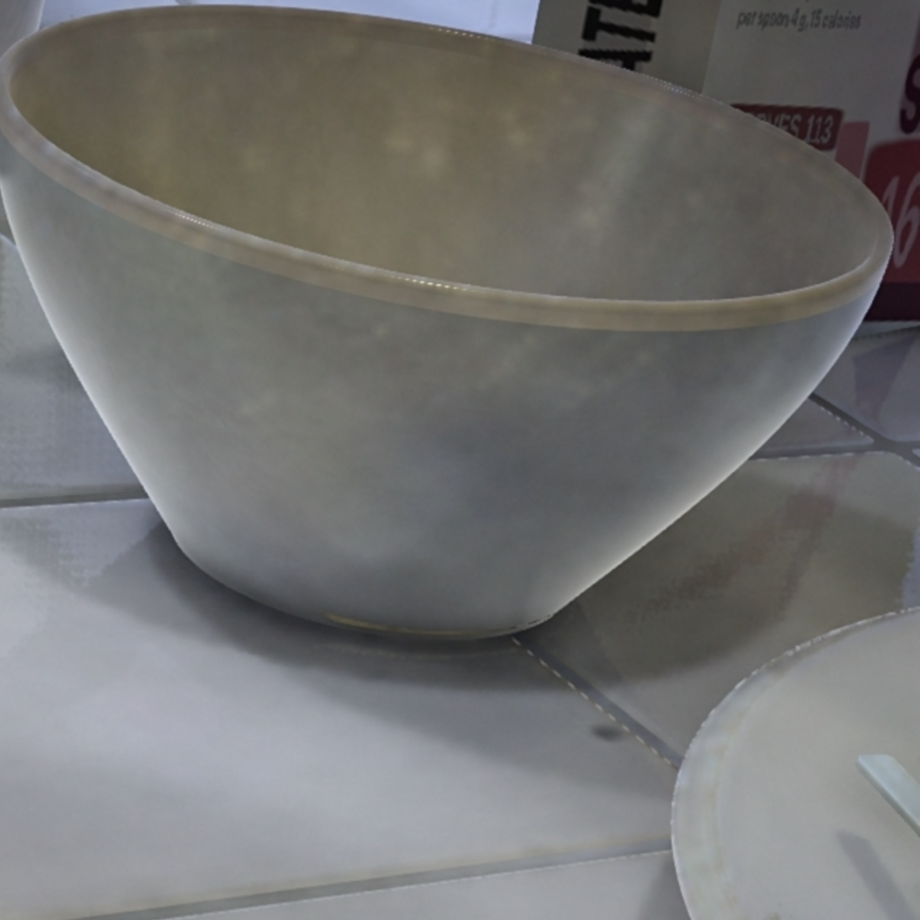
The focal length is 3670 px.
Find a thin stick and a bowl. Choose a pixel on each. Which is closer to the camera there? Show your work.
Thin stick: pixel (882, 768), depth ≈ 41.1 cm
Bowl: pixel (430, 266), depth ≈ 56.2 cm
Comparison: 41.1 < 56.2
Answer: thin stick
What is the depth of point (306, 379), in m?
0.46
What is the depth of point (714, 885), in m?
0.39
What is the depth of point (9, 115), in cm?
48.2
